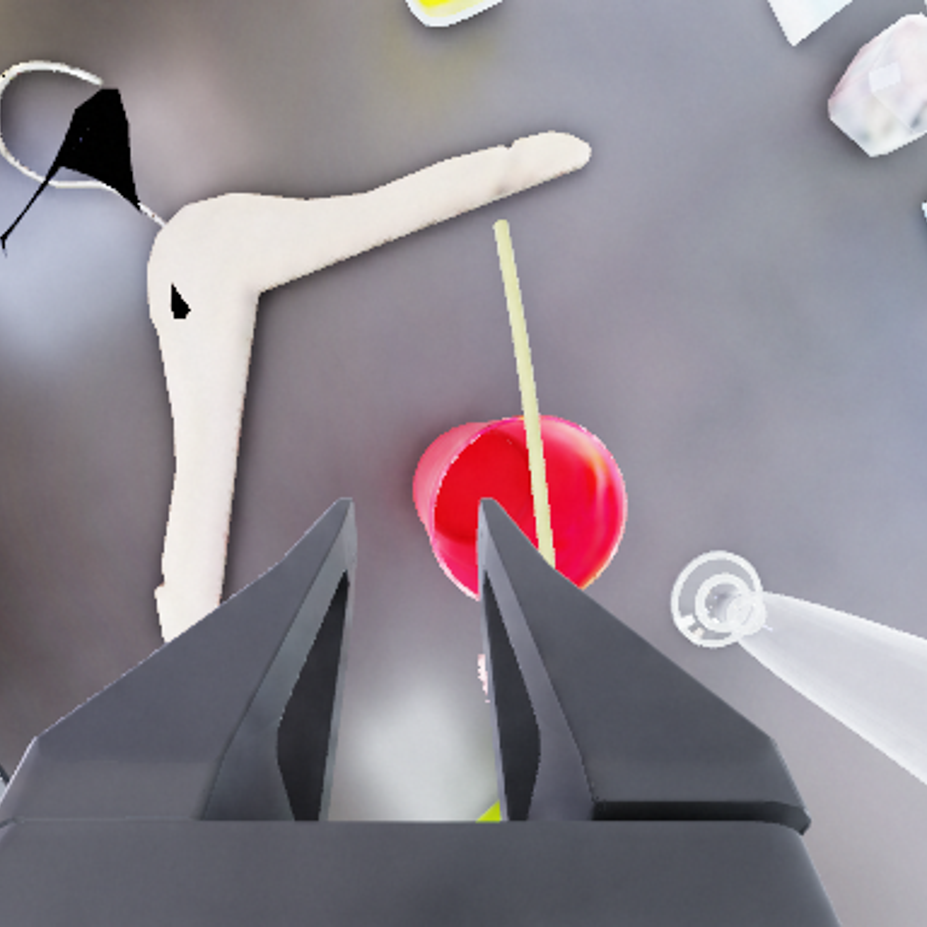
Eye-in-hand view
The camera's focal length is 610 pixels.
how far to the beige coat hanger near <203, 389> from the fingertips about 18.5 cm
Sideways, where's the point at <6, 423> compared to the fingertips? left 19.0 cm
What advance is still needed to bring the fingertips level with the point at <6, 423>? about 13.5 cm
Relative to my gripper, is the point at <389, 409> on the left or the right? left
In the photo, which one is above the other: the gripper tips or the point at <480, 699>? the gripper tips
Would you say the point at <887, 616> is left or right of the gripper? right
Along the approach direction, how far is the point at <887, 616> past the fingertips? about 12.8 cm
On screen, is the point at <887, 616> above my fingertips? no
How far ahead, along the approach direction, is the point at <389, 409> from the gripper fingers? about 15.8 cm
